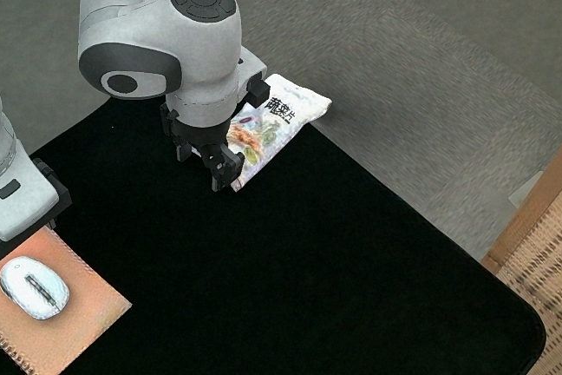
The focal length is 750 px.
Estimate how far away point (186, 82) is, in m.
0.832
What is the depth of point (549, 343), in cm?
116.4
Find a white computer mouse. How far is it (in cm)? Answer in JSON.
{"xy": [45, 300], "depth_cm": 93.0}
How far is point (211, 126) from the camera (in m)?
0.903
